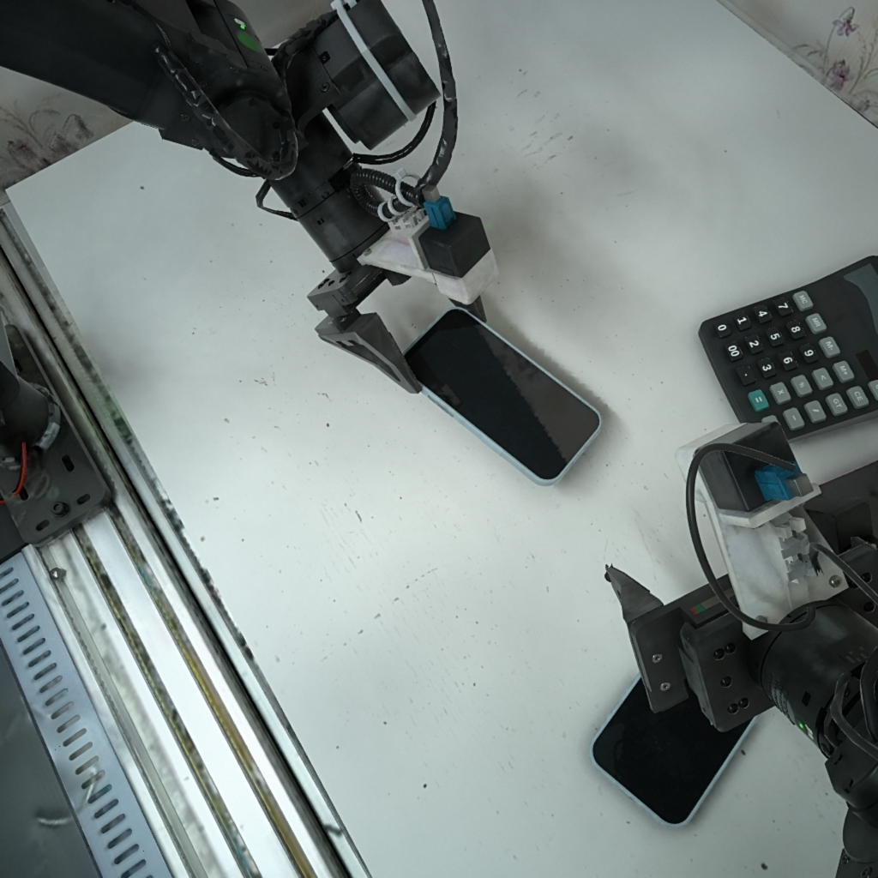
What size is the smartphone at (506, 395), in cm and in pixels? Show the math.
True span ≈ 14.5 cm
Opposite edges: (426, 331), (577, 452)
Span in the image = √((577 − 426)² + (452 − 331)²) = 193 px
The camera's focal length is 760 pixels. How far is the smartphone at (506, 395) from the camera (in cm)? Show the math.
Depth = focal length × true span ÷ span in the image = 760 × 14.5 ÷ 193 = 57.1 cm
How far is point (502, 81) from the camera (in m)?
0.740
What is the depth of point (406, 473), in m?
0.590
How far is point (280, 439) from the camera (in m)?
0.610
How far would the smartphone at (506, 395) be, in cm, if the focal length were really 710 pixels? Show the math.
Depth = focal length × true span ÷ span in the image = 710 × 14.5 ÷ 193 = 53.3 cm
